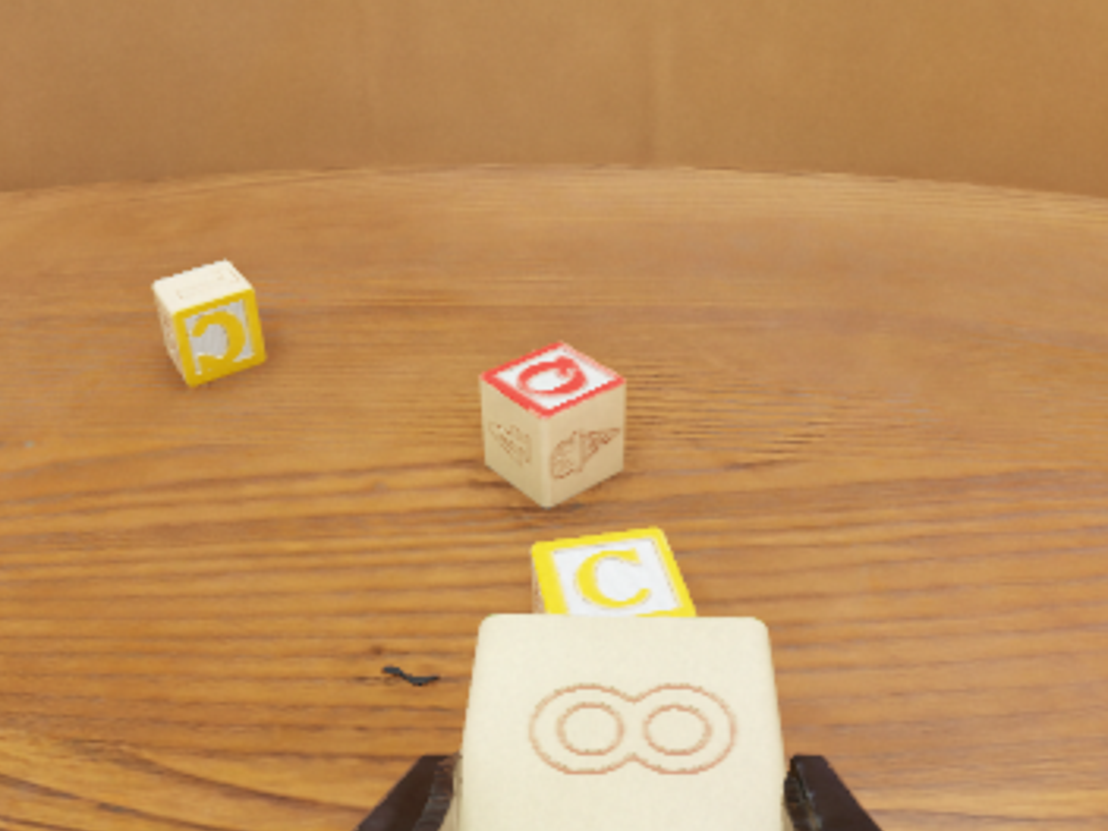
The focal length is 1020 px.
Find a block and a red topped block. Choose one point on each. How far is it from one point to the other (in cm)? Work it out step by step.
Block: at (196, 325), depth ≈ 32.0 cm
Red topped block: at (546, 457), depth ≈ 26.4 cm
Difference in the image plane ≈ 12.5 cm
Depth difference = 32.0 - 26.4 = 5.6 cm
Total distance = √(difference in the image plane² + depth difference²) = √(12.5² + 5.6²) = 13.7 cm
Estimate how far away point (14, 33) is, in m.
0.482
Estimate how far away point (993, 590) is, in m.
0.245
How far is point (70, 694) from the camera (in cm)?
22.2
